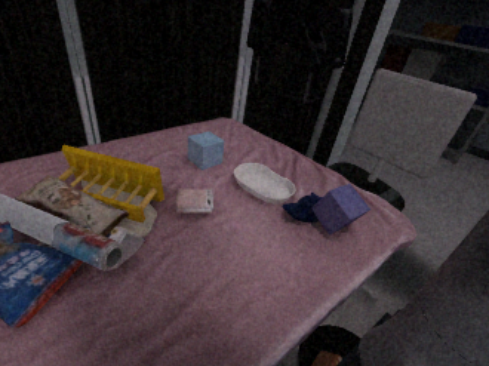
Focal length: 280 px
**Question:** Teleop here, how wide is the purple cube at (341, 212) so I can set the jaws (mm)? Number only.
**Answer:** 96

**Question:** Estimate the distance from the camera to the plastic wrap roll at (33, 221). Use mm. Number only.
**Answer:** 465

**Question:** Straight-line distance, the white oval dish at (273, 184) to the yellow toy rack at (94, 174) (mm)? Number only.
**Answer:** 423

